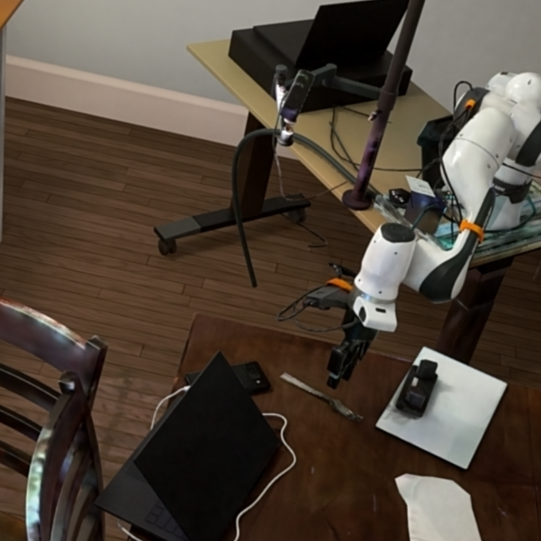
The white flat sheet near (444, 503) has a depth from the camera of 6.7 feet.
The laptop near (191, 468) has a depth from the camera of 6.2 feet.
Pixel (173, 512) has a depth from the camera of 6.0 feet.
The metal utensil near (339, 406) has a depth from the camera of 7.3 feet.
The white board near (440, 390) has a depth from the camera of 7.5 feet.
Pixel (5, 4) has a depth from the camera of 10.1 feet.
